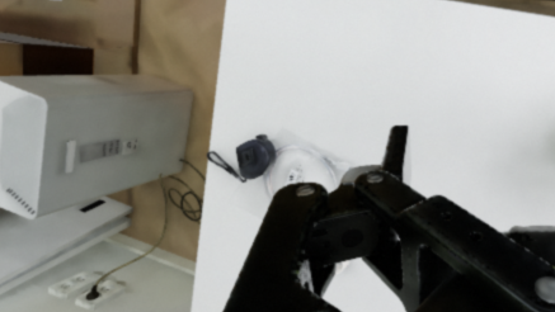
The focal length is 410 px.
Tell me the distance between the camera and the air cleaner at pixel 50,133.
[1] 63.0 centimeters
[2] 30.7 centimeters
[3] 129.6 centimeters
3
Which one is closer up, the white board at pixel 66,254 or the spot at pixel 384,107?
[1] the spot at pixel 384,107
[2] the white board at pixel 66,254
1
Check whether the distance from the camera to the spot at pixel 521,67 exceeds 20 centimeters.
[1] Yes
[2] No
1
Looking at this photo, what's the depth of the spot at pixel 121,86?
[1] 291.4 centimeters
[2] 557.8 centimeters
[3] 152.2 centimeters
3
The spot at pixel 382,50 vs the spot at pixel 151,123, which is nearer the lens?
[1] the spot at pixel 382,50
[2] the spot at pixel 151,123
1
How far is the spot at pixel 517,275 from where the picture was taken?
[1] 6.7 centimeters
[2] 3.2 centimeters
1
